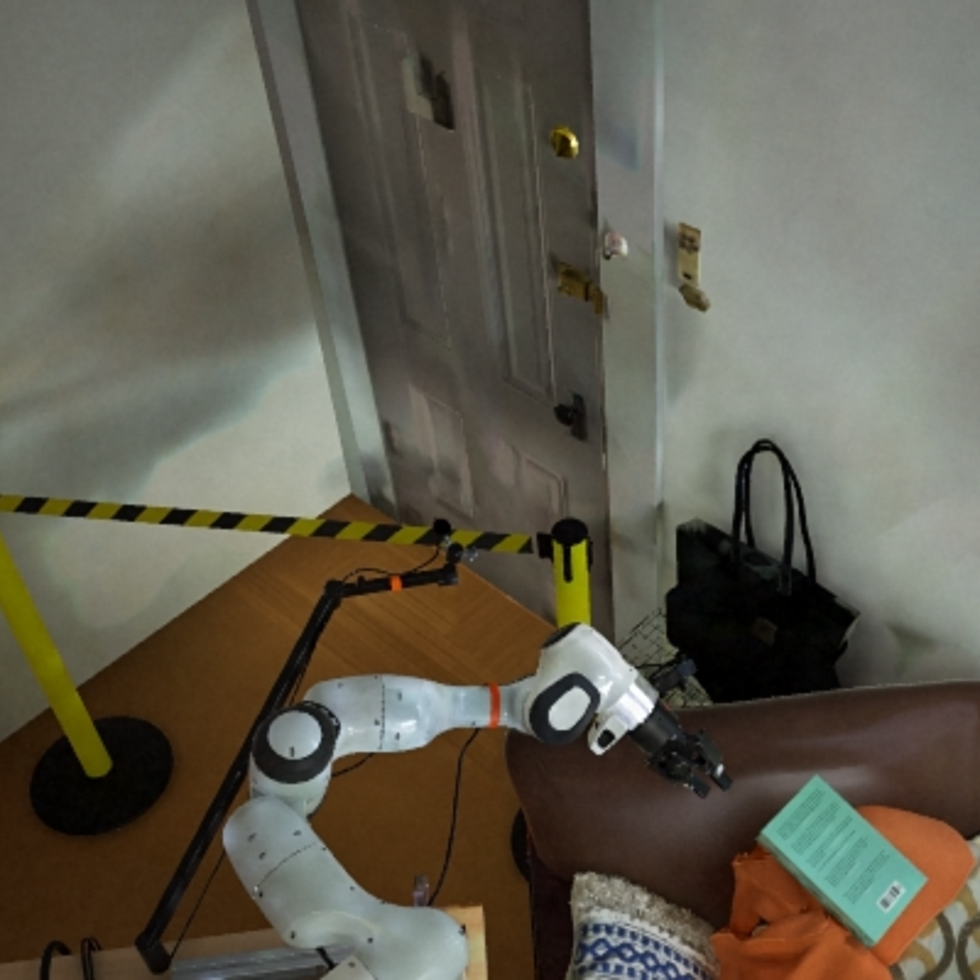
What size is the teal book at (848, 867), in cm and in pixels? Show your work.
Physical span ~ 23.5 cm
Edge pixels: (784, 807), (898, 914)
Span in pixels = sqrt((898 - 784)**2 + (914 - 807)**2) = 156 px
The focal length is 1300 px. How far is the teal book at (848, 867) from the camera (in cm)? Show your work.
Depth = focal length * physical span / span in pixels = 1300 * 23.5 / 156 = 195.8 cm
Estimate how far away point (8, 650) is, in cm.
314.5
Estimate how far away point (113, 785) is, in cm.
312.5
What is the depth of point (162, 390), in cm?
314.7
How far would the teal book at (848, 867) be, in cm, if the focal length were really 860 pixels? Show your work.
Depth = focal length * physical span / span in pixels = 860 * 23.5 / 156 = 129.6 cm
